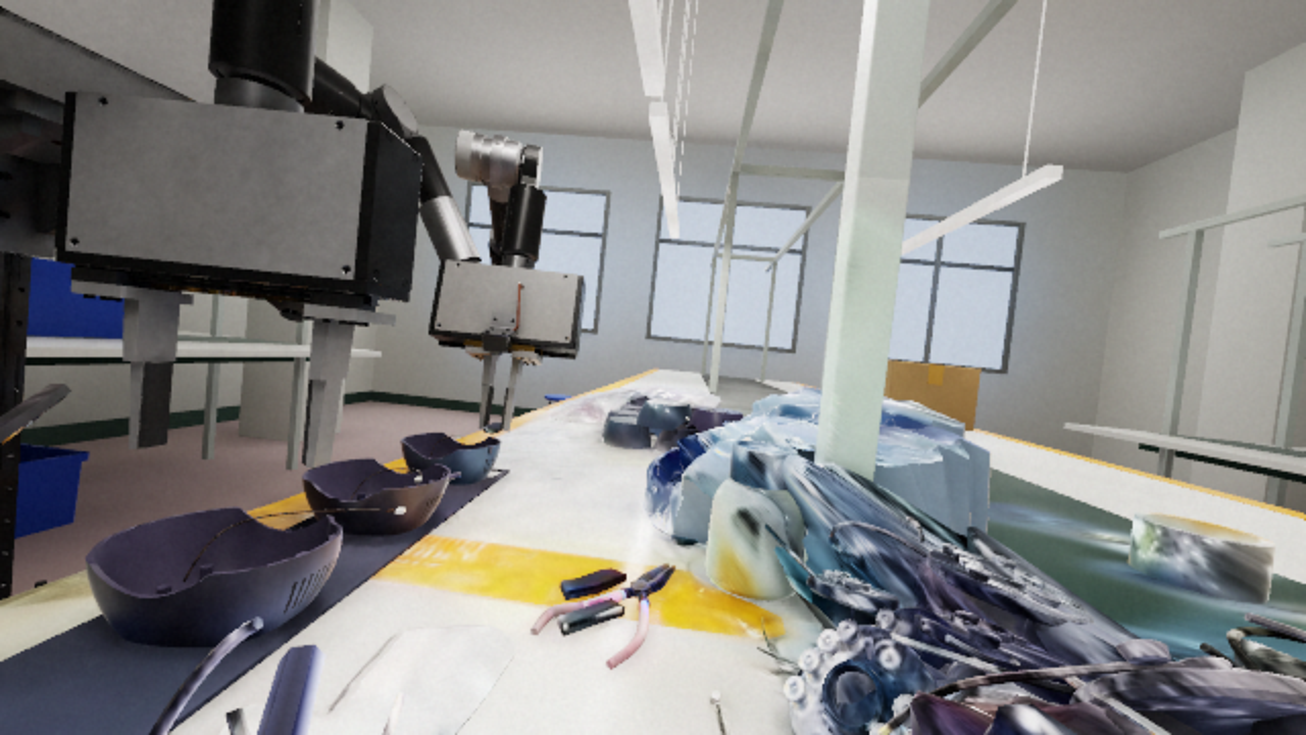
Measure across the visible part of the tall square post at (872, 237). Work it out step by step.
Physical size ≈ 4.2 cm
Endpoints: (839, 234), (901, 241)
Size in the image = √((901 − 839)² + (241 − 234)²) = 62 px
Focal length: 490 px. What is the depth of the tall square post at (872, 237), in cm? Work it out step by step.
Distance from the camera = focal length × physical size ÷ size in the image = 490 × 4.2 ÷ 62 = 33.2 cm
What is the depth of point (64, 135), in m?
0.235
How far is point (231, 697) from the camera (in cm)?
20.9
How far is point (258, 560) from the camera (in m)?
0.300
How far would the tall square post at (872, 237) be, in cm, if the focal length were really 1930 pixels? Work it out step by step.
Distance from the camera = focal length × physical size ÷ size in the image = 1930 × 4.2 ÷ 62 = 130.7 cm
